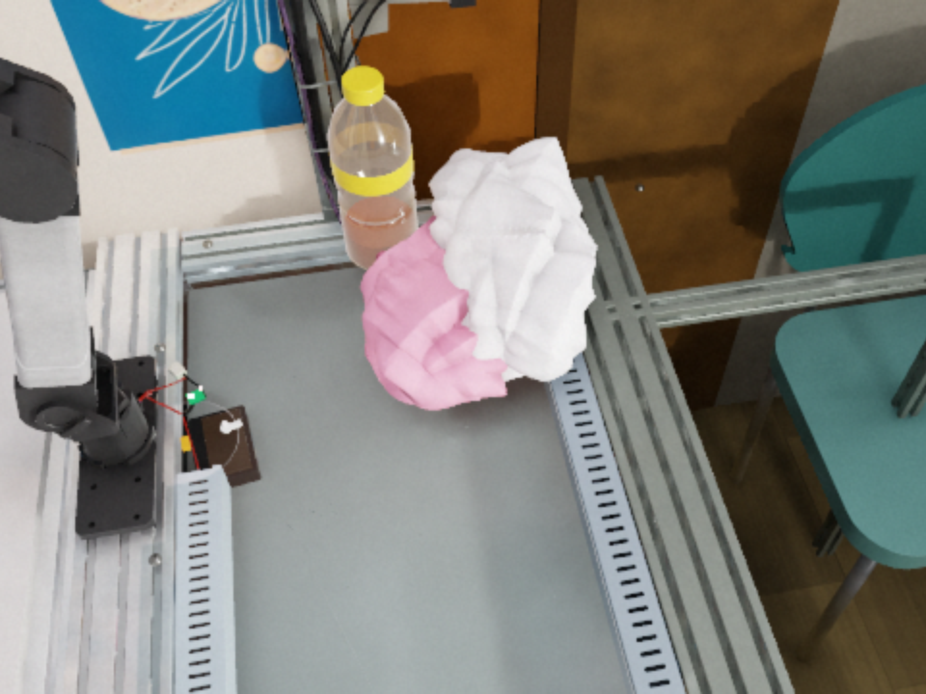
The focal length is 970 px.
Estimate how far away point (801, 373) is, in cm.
144.7
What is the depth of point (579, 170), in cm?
137.2
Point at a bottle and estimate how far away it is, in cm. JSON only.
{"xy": [365, 124], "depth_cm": 94.7}
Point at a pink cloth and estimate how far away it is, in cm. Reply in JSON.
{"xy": [411, 371], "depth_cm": 97.8}
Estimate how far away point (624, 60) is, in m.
1.238
